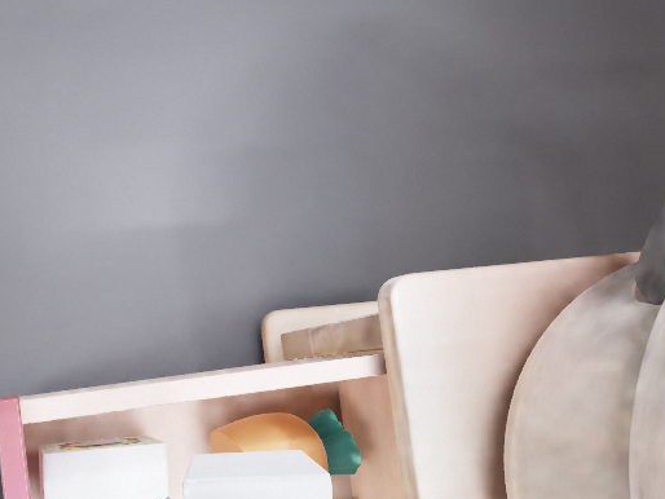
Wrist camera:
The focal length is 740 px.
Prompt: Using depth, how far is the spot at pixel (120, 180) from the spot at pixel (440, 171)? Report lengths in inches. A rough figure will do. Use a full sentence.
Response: From the spot at pixel (120, 180) to the spot at pixel (440, 171) it is 5 in.

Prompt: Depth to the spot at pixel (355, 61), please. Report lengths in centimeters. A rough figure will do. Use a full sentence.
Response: From the viewpoint of this photo, the spot at pixel (355, 61) is 32 cm away.

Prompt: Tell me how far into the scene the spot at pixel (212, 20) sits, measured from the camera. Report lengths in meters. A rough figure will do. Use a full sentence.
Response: The spot at pixel (212, 20) has a depth from the camera of 0.30 m.

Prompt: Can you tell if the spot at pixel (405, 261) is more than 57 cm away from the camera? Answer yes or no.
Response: no

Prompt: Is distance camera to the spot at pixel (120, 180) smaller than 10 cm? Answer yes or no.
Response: no

